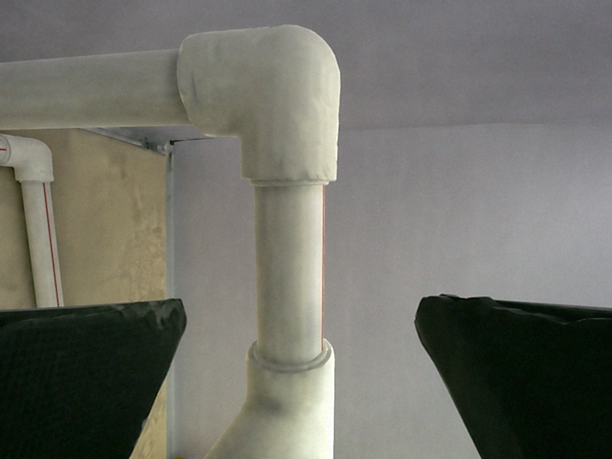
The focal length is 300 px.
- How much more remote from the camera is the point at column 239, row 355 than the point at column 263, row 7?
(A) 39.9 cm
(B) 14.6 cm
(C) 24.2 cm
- A
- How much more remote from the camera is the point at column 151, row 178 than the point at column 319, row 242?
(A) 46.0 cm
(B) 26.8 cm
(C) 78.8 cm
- A
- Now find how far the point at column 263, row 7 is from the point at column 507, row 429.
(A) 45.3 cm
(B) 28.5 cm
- B
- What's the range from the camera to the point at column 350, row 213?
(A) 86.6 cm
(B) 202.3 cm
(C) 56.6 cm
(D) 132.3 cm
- C
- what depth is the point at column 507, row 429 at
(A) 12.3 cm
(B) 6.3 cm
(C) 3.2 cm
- B
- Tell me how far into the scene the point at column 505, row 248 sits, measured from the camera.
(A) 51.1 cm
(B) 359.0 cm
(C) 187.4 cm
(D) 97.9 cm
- A
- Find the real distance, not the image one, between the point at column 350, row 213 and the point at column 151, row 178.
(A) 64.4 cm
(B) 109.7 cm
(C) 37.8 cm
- C
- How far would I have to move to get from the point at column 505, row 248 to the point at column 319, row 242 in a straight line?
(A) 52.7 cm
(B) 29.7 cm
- A
